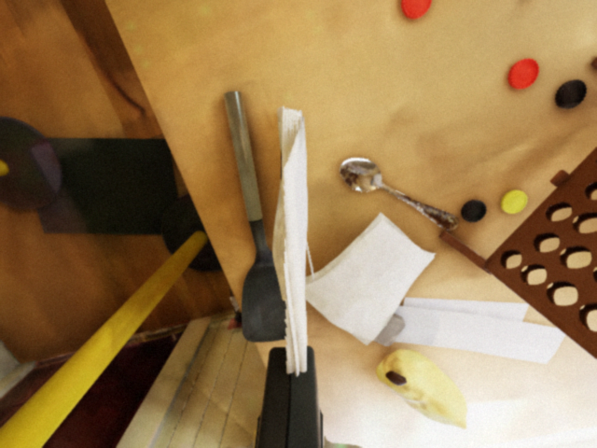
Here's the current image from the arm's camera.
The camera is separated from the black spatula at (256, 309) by 42 cm.
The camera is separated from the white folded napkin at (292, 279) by 6 cm.
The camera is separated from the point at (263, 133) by 37 cm.
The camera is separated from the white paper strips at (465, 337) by 46 cm.
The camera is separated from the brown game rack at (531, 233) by 33 cm.
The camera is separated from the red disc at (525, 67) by 33 cm.
